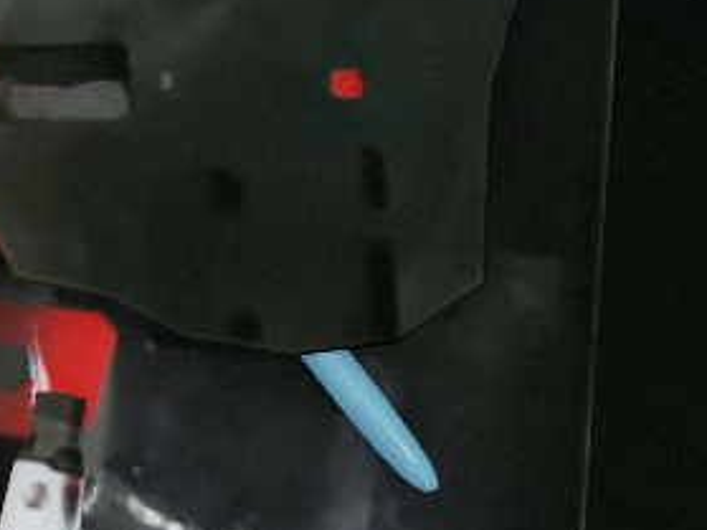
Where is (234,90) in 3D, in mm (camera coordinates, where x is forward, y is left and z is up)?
(247, 27, 39)

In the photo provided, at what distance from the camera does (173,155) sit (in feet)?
0.783

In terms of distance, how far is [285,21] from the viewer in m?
0.254

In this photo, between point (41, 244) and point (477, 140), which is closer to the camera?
point (41, 244)

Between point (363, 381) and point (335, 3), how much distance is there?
0.295ft

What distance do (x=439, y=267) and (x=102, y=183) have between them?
0.245 feet

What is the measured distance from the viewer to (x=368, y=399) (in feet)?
0.751

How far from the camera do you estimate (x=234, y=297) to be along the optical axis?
0.230 metres

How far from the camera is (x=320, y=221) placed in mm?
239

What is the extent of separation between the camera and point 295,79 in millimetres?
251

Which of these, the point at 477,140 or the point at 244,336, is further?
the point at 477,140

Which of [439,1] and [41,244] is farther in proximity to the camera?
[439,1]

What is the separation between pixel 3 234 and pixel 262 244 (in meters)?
0.055

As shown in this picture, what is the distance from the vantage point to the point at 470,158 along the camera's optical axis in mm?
253

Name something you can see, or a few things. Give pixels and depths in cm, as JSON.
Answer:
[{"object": "light blue handle", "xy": [373, 419], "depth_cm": 22.8}]

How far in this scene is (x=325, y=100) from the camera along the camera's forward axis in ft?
0.822

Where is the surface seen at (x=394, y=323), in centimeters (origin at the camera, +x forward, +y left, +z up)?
(23.5, -0.8, -1.2)

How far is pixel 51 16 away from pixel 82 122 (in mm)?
28
